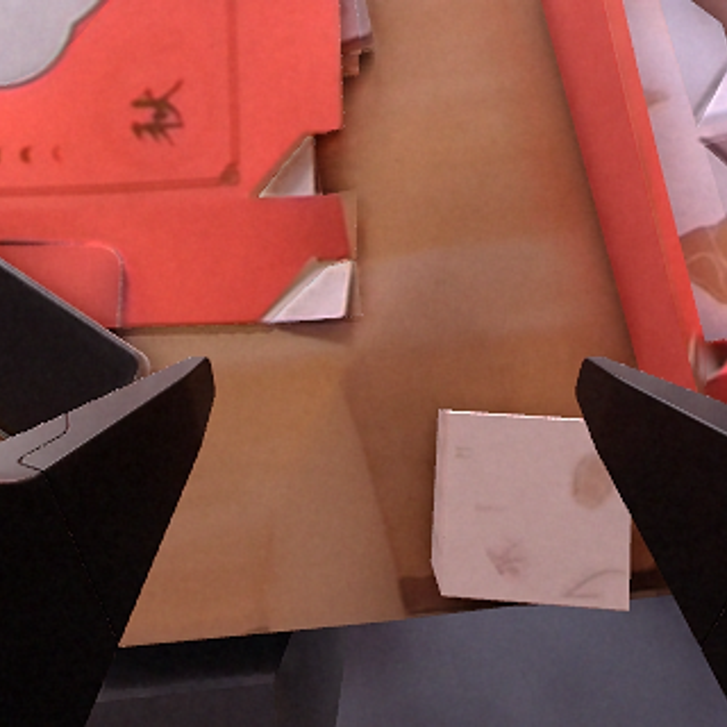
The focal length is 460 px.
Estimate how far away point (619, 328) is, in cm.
25.8
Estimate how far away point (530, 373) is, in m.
0.258
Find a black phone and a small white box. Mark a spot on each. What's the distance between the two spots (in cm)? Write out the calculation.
Black phone: at (3, 319), depth ≈ 25.9 cm
Small white box: at (550, 475), depth ≈ 21.0 cm
Offset in the image plane ≈ 29.6 cm
Depth offset = 25.9 − 21.0 = 4.9 cm
Total distance = √(offset in the image plane² + depth offset²) = √(29.6² + 4.9²) = 30.0 cm
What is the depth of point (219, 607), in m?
0.254
